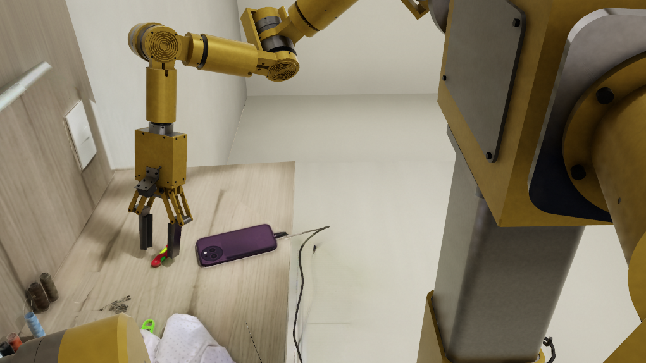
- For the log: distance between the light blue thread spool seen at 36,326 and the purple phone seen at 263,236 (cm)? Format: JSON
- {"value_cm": 41.2}
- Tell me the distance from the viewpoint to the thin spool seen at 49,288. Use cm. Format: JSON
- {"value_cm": 84.1}
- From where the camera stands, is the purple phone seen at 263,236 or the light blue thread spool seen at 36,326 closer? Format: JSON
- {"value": "light blue thread spool"}
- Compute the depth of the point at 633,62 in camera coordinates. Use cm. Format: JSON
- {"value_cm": 31.6}
